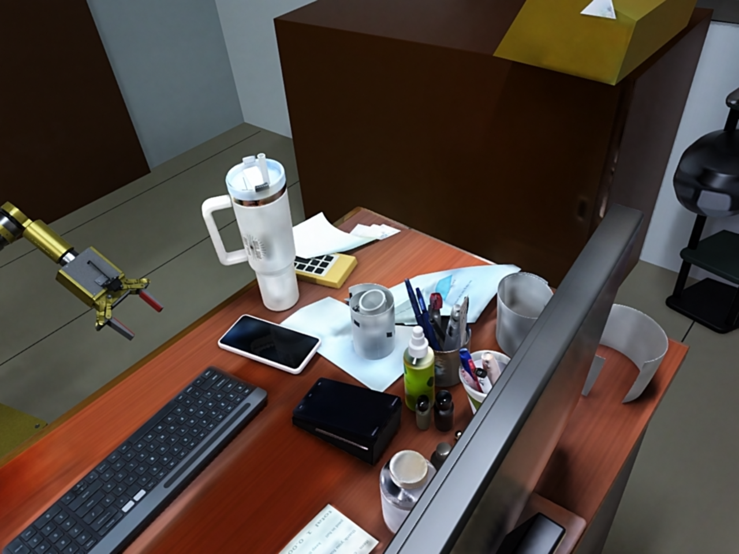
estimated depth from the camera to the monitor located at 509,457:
37 cm.
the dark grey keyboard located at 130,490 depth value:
77 cm.
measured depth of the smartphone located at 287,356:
94 cm.
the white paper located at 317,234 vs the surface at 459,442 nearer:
The surface at 459,442.
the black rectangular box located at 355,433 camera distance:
76 cm.
